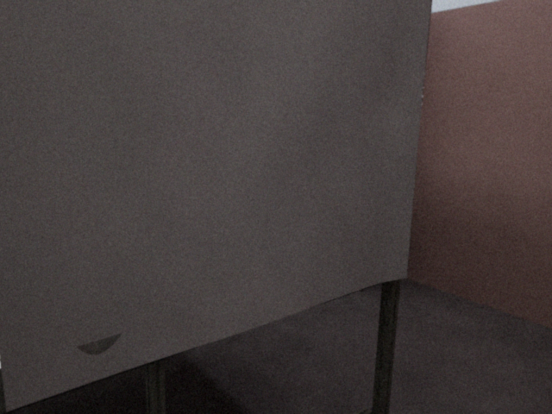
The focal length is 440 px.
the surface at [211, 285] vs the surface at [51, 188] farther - The surface at [211, 285].
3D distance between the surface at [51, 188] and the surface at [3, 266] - 14 cm.
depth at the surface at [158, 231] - 81 cm.
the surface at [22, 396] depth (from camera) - 70 cm.
